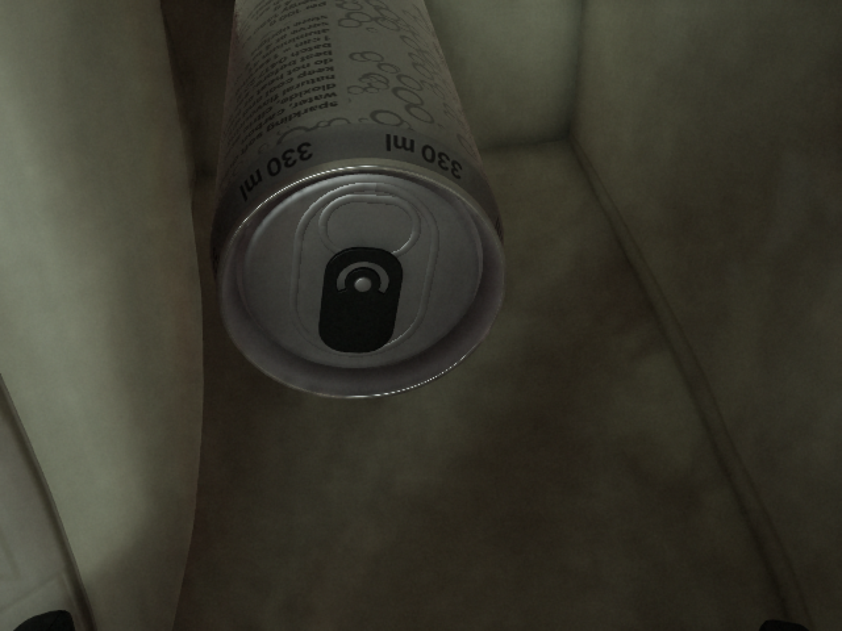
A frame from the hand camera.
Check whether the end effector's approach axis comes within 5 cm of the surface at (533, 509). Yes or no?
no
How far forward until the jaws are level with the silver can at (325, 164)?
Roughly 7.9 cm ahead of the tips.
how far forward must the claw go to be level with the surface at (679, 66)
That'd be 18.3 cm.
